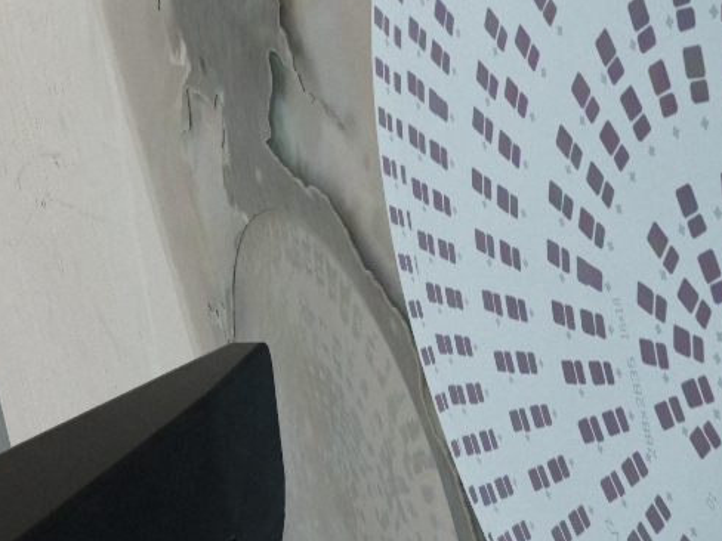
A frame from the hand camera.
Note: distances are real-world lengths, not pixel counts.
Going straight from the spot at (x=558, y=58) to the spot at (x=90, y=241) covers 41.0 centimetres.
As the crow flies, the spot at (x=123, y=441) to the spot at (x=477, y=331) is 8.8 centimetres.
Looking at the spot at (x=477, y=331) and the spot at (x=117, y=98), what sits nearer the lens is the spot at (x=477, y=331).
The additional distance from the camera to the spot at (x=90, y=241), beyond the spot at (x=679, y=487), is 39.5 centimetres.
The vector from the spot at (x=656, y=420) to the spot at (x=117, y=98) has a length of 30.7 centimetres.
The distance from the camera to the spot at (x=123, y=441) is 6.2 centimetres.
